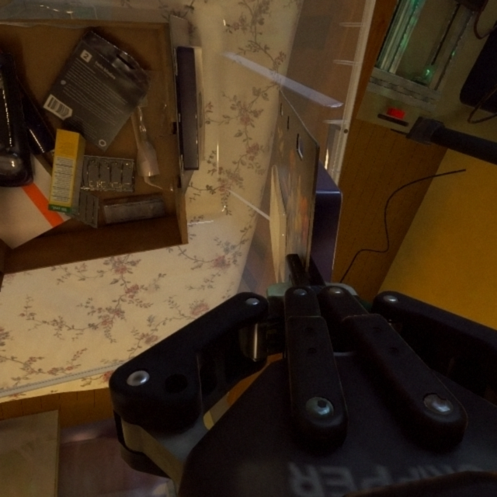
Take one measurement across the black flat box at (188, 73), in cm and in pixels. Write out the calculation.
Real size ≈ 18.6 cm
Opposite edges: (184, 19), (195, 169)
Size in the image = √((195 - 184)² + (169 - 19)²) = 150 px
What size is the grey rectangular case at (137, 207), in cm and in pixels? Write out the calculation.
Real size ≈ 9.3 cm
Opposite edges: (103, 212), (163, 205)
Size in the image = √((163 - 103)² + (212 - 205)²) = 60 px
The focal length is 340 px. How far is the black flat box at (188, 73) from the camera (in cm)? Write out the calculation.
Distance from the camera = focal length · real size / size in the image = 340 · 18.6 / 150 = 42.2 cm
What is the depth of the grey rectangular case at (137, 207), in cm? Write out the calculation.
Distance from the camera = focal length · real size / size in the image = 340 · 9.3 / 60 = 52.7 cm
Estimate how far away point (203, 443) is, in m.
0.073
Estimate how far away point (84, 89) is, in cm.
43.8
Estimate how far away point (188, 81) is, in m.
0.406
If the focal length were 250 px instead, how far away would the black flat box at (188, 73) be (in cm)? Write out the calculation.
Distance from the camera = focal length · real size / size in the image = 250 · 18.6 / 150 = 31.0 cm
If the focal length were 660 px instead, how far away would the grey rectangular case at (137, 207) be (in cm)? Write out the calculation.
Distance from the camera = focal length · real size / size in the image = 660 · 9.3 / 60 = 102.3 cm
